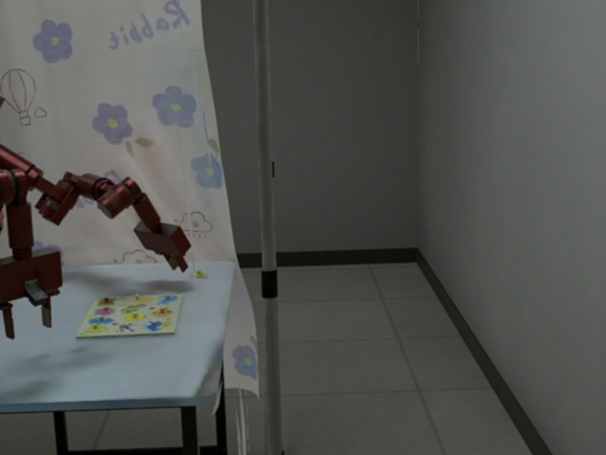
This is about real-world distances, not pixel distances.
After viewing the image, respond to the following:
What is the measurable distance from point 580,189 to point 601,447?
0.69 meters

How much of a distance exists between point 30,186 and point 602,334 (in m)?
1.57

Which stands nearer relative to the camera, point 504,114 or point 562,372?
point 562,372

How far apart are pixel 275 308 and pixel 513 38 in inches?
75.68

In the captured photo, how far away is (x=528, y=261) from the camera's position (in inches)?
119.84

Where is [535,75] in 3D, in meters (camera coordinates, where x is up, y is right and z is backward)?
(0.483, 0.741, -2.879)

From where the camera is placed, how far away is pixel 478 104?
3.69 metres

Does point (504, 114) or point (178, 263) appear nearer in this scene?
point (178, 263)

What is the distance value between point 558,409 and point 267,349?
4.910 feet

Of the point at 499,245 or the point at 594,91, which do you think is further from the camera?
the point at 499,245

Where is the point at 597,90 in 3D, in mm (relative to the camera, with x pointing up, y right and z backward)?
(354, 761, -2338)

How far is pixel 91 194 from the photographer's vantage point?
2.32 m

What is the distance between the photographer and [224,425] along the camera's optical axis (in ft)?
8.89

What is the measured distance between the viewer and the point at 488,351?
3.68m

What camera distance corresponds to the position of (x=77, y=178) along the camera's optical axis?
95.05 inches

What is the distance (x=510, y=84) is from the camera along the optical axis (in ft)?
10.45

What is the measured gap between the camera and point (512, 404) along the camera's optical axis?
327.0cm

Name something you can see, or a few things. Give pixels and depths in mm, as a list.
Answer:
- cream ocean puzzle board (142, 307): 2252 mm
